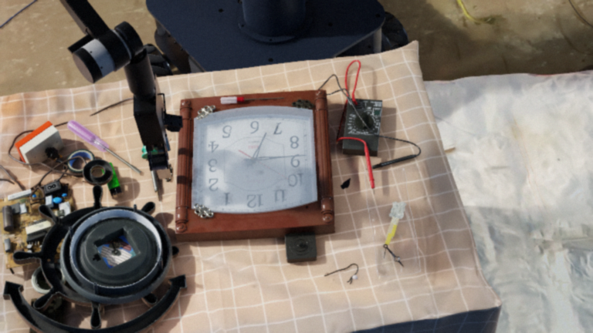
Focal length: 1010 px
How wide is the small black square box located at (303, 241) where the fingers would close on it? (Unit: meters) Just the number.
0.06
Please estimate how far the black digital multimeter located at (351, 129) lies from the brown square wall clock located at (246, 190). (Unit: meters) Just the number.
0.25
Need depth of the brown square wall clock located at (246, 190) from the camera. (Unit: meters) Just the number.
1.92
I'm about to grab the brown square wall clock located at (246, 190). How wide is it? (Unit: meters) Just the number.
0.30
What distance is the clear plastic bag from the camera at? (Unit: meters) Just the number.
1.87
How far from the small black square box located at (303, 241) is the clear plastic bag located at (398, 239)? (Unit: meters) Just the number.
0.17
